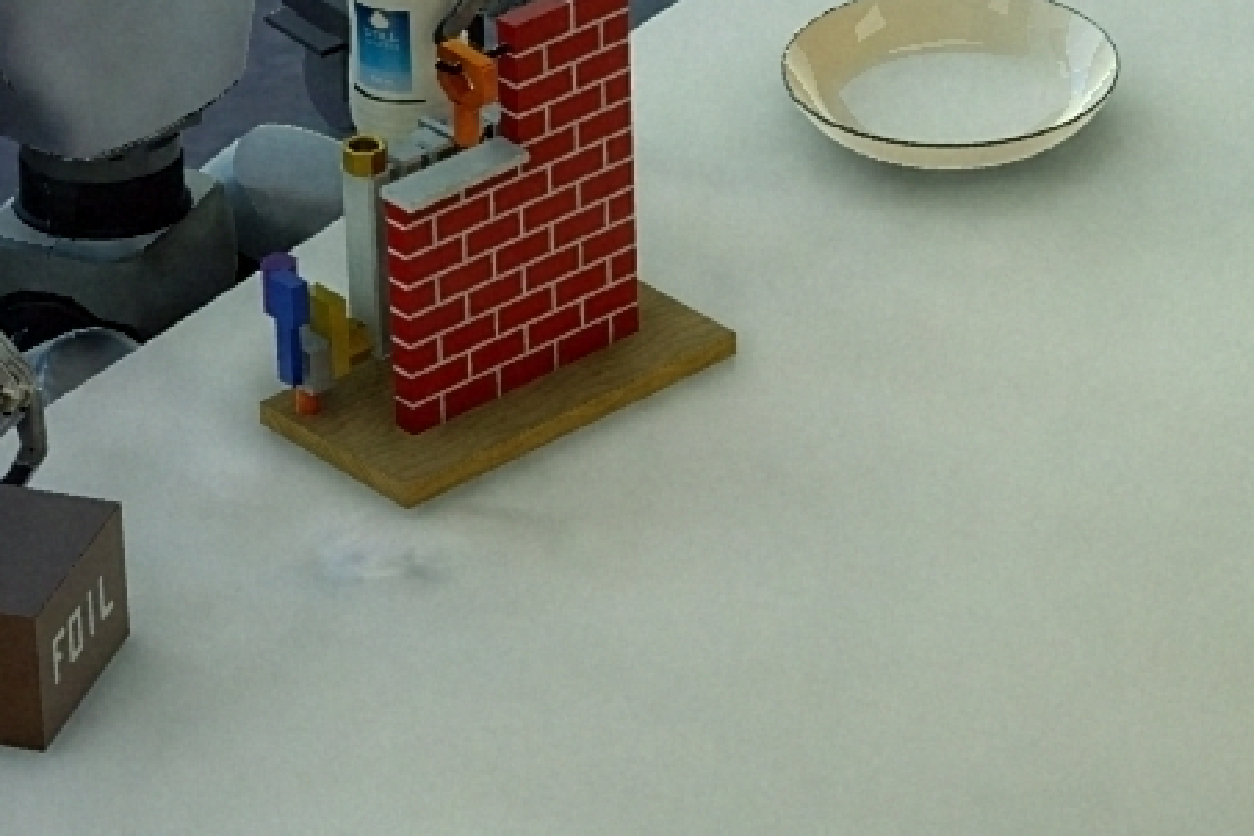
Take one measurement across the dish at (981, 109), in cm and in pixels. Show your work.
Actual size: about 18.2 cm
Opposite edges: (780, 76), (1117, 76)
Apparent size = 1117 - 780 = 337 px
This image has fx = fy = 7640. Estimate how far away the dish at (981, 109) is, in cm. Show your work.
Depth = focal length * actual size / apparent size = 7640 * 18.2 / 337 = 412.6 cm
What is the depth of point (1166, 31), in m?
4.223
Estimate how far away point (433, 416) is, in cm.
382.9
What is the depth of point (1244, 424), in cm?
385.4
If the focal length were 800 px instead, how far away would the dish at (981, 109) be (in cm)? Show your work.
Depth = focal length * actual size / apparent size = 800 * 18.2 / 337 = 43.2 cm
